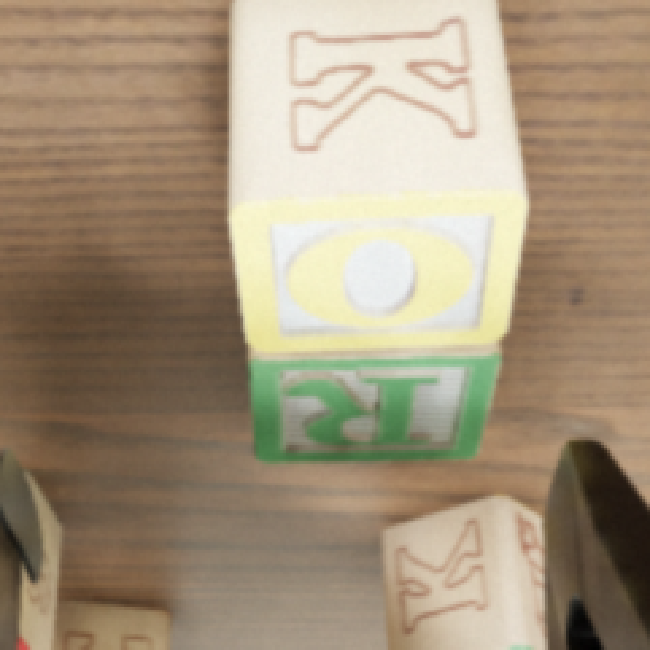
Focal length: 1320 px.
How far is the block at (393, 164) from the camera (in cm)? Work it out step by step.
Real size ≈ 2.9 cm
Endpoints: (229, 171), (520, 159)
Size in the image = √((520 − 229)² + (171 − 159)²) = 291 px
Depth = focal length × real size / size in the image = 1320 × 2.9 / 291 = 13.2 cm
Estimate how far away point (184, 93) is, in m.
0.163
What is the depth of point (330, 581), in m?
0.297
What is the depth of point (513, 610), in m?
0.245
